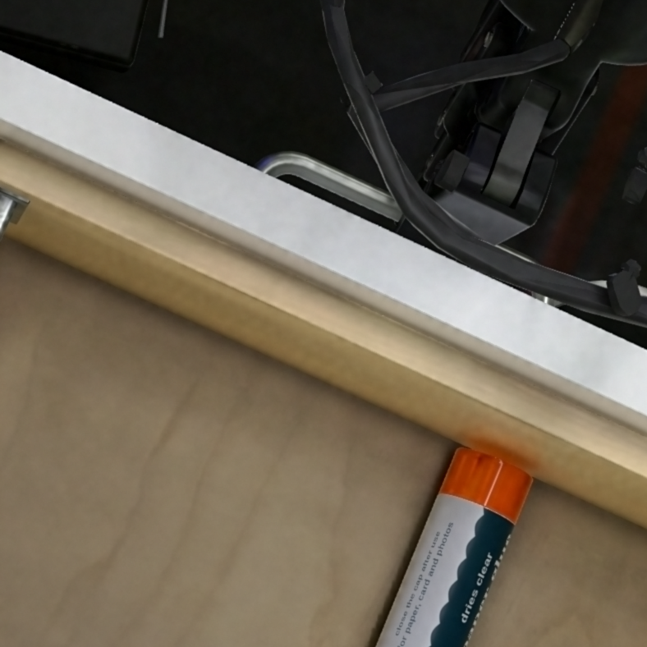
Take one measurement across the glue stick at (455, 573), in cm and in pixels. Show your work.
Actual size ≈ 2.7 cm
Endpoints: (412, 556), (490, 588)
Size in pixels = √((490 - 412)² + (588 - 556)²) = 84 px
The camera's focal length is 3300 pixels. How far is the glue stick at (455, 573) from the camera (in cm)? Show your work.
Distance = focal length · actual size / size in pixels = 3300 · 2.7 / 84 = 106.1 cm
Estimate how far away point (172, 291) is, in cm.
103.5
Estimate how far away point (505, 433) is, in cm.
103.9
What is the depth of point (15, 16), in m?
1.704
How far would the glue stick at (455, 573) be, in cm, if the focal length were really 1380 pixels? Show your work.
Distance = focal length · actual size / size in pixels = 1380 · 2.7 / 84 = 44.4 cm
